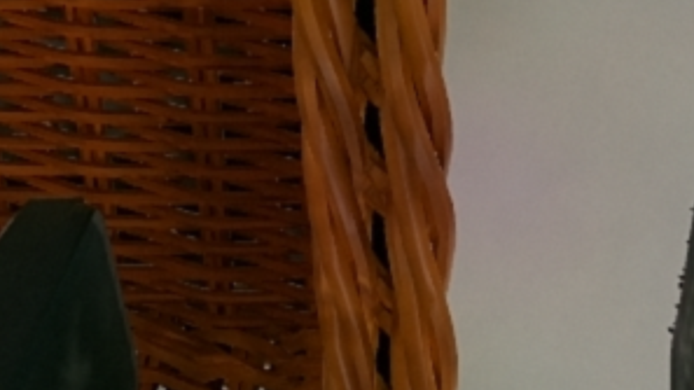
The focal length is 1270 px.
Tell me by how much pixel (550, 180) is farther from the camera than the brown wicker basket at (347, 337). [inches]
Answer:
3.7 inches.
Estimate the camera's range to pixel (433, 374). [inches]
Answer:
5.1 inches.
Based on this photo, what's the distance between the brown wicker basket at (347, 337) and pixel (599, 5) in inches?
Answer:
3.8 inches.
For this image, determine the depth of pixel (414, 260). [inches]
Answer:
4.8 inches.
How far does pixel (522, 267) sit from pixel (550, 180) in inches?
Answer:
0.8 inches.
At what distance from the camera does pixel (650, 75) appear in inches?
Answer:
8.2 inches.
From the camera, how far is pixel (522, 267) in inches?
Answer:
9.2 inches.
